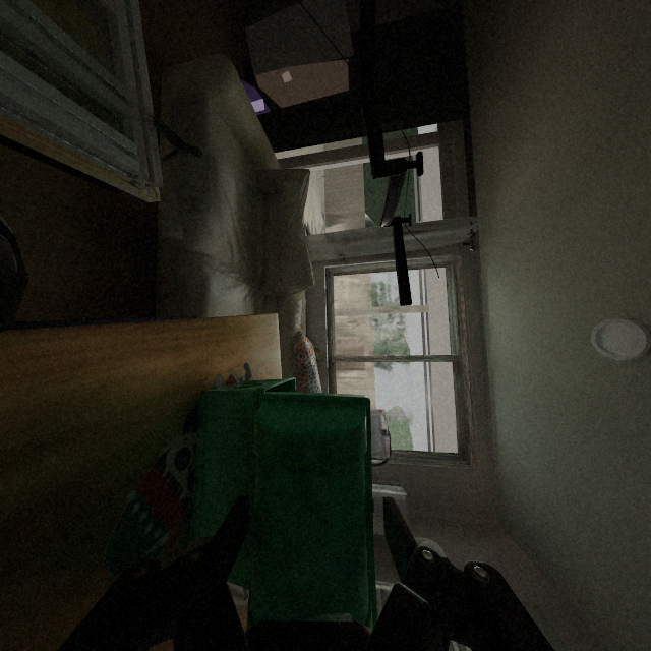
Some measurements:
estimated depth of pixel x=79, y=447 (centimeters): 9.8
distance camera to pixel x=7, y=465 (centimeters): 7.8
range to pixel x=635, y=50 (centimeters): 81.2
